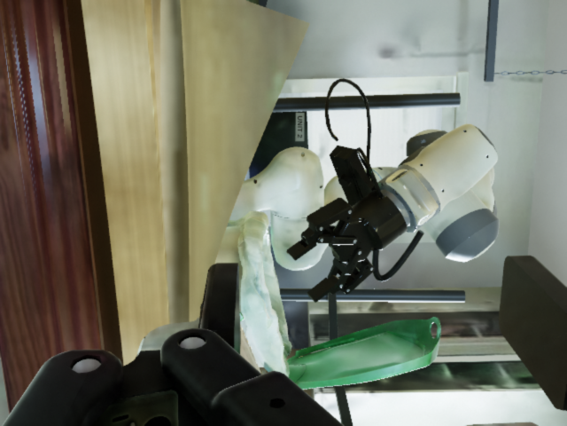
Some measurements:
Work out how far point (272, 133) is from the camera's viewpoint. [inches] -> Approximately 63.4 in.
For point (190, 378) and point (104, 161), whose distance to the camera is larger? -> That would be point (104, 161).
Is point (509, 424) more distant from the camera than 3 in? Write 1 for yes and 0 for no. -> 1
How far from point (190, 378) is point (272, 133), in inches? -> Approximately 59.8 in.
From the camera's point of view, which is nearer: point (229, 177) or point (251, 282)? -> Closer: point (229, 177)
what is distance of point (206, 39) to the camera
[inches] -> 11.1 in.
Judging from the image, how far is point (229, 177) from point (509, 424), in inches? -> 7.0 in
